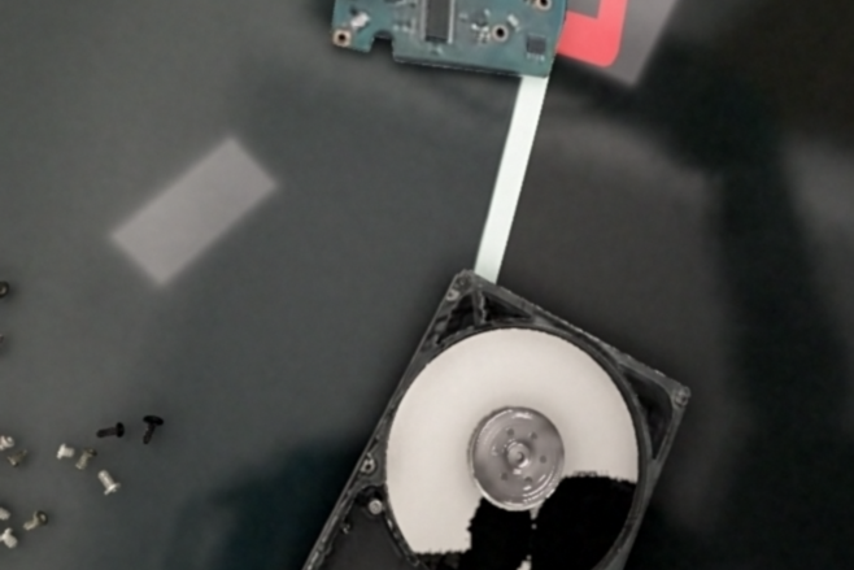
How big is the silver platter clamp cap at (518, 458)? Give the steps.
Actual size ≈ 2.3 cm
Opposite edges: (518, 406), (518, 506)
Apparent size = 506 - 406 = 100 px
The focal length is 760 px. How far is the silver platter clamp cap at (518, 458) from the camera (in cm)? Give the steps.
Depth = focal length * actual size / apparent size = 760 * 2.3 / 100 = 17.5 cm
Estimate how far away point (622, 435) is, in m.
0.197
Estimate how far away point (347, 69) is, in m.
0.209
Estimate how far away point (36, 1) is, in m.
0.195
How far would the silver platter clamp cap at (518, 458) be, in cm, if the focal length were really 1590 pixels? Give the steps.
Depth = focal length * actual size / apparent size = 1590 * 2.3 / 100 = 36.6 cm
